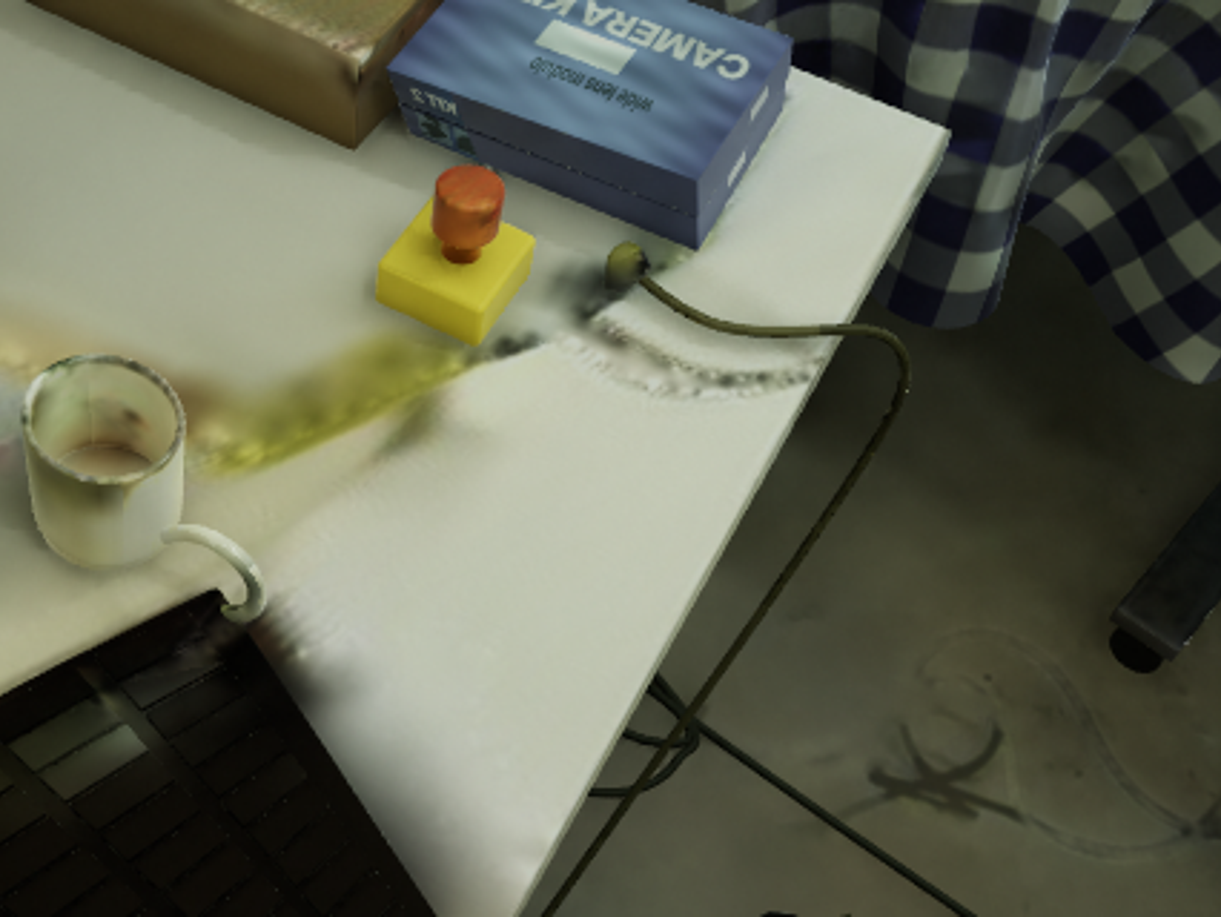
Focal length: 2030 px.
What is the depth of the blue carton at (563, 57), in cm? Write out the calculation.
True span ≈ 20.4 cm
Edge pixels: (438, 8), (753, 131)
Apparent span = sqrt((753 - 438)^2 + (131 - 8)^2) = 338 px
Distance from the camera = focal length * true span / apparent span = 2030 * 20.4 / 338 = 122.5 cm
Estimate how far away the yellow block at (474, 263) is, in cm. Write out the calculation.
True span ≈ 7.2 cm
Edge pixels: (412, 220), (515, 292)
Apparent span = sqrt((515 - 412)^2 + (292 - 220)^2) = 126 px
Distance from the camera = focal length * true span / apparent span = 2030 * 7.2 / 126 = 116.0 cm
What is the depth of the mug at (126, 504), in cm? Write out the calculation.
True span ≈ 7.7 cm
Edge pixels: (49, 541), (183, 477)
Apparent span = sqrt((183 - 49)^2 + (541 - 477)^2) = 148 px
Distance from the camera = focal length * true span / apparent span = 2030 * 7.7 / 148 = 105.6 cm
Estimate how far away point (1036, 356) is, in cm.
221.7
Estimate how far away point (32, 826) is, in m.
0.926
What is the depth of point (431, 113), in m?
1.216
